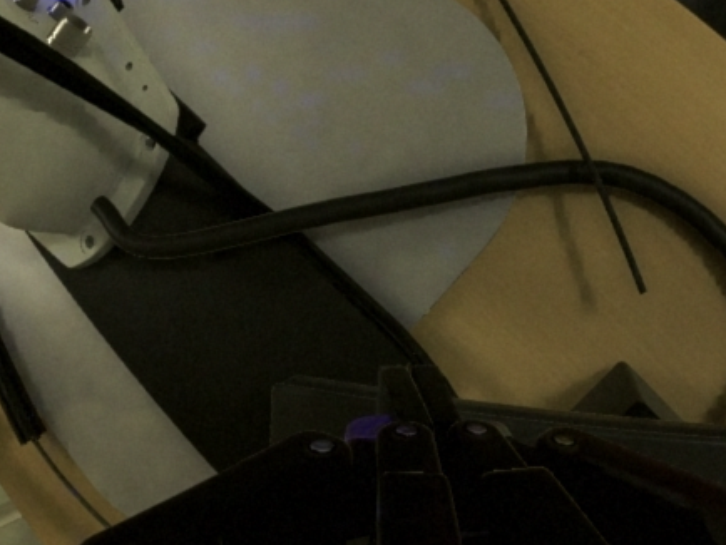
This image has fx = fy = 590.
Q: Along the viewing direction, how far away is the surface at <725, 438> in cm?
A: Approximately 17.6 centimetres
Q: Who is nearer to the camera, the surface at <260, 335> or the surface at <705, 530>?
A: The surface at <705, 530>
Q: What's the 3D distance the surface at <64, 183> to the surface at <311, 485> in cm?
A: Approximately 28.4 centimetres
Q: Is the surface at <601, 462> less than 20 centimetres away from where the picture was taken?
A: Yep
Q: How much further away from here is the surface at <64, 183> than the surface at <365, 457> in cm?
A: Approximately 19.7 centimetres
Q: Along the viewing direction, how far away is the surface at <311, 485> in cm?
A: Approximately 10.5 centimetres
